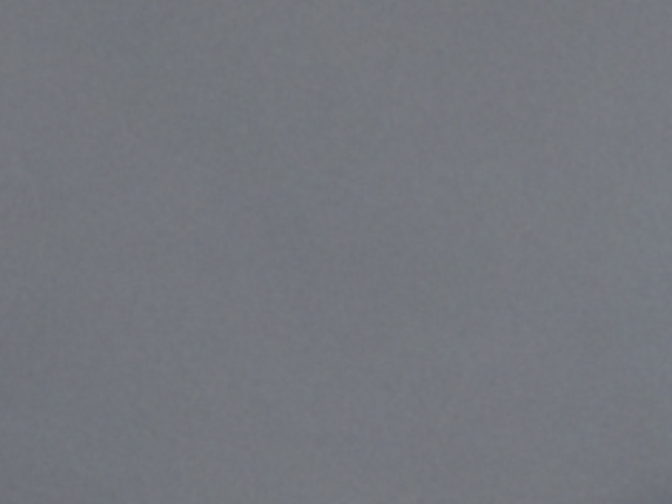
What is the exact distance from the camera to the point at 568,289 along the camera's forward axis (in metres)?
0.13

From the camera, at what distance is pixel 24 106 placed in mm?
132

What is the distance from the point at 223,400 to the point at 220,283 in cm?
1.3

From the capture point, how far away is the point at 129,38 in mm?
128

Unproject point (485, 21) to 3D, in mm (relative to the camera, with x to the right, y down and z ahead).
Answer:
(14, -21, 124)

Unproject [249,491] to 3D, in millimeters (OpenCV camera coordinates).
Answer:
(-9, 25, 147)

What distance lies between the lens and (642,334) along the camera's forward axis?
0.14m

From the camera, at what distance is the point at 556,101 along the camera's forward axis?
127mm

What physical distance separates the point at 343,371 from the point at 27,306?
0.105 feet

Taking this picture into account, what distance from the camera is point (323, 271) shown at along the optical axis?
0.14 m

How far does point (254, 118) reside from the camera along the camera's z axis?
0.428 ft

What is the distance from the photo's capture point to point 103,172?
13.4 cm

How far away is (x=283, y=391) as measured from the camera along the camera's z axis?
0.465 feet

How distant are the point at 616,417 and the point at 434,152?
0.03 meters

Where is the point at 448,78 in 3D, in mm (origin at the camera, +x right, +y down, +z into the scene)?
(10, -16, 127)
